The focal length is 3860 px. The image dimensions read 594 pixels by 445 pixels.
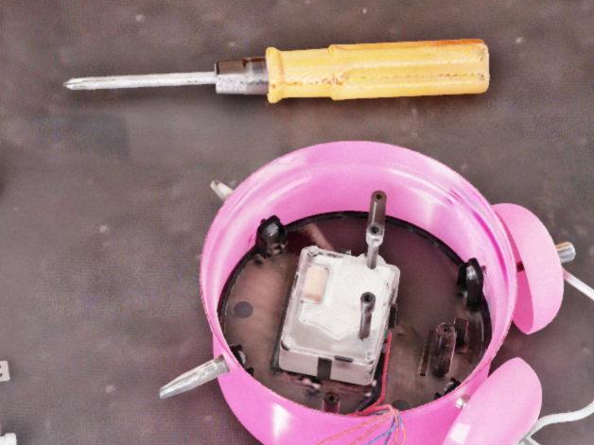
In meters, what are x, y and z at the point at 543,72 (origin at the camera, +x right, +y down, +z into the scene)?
(0.097, -0.059, 1.521)

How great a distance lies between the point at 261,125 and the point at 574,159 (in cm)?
12.3

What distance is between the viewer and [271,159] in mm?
1496

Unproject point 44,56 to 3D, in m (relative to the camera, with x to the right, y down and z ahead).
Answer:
(-0.099, -0.065, 1.517)

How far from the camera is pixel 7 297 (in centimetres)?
146.1

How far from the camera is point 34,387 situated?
1442mm

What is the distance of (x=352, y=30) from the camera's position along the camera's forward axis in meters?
1.528

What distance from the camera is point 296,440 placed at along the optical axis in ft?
4.627

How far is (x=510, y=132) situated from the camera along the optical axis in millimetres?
1506

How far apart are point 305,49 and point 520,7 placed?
89 mm

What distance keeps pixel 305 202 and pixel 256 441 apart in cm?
9.3

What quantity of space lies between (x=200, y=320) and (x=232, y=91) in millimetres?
97

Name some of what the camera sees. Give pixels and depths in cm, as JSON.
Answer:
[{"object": "pink alarm clock", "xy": [379, 233], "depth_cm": 140.9}]

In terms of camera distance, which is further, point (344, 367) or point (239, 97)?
point (239, 97)

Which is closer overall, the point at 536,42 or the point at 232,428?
the point at 232,428

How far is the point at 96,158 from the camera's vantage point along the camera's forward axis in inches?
58.81

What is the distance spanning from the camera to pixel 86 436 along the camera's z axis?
1.432 metres
